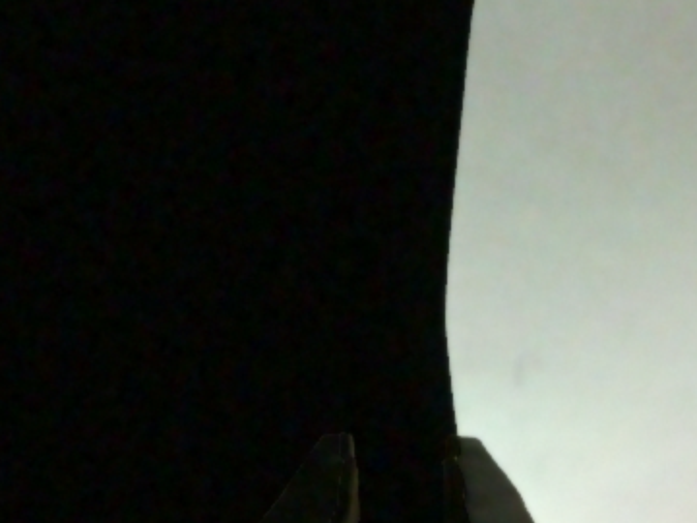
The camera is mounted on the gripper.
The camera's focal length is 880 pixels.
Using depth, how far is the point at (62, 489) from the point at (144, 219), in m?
0.04 metres
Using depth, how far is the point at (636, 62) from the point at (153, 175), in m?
0.23 metres
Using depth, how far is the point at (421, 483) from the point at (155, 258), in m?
0.06 metres
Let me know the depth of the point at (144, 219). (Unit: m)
0.14 metres
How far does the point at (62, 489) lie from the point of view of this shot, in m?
0.12 metres
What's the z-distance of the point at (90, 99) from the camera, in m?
0.16 metres
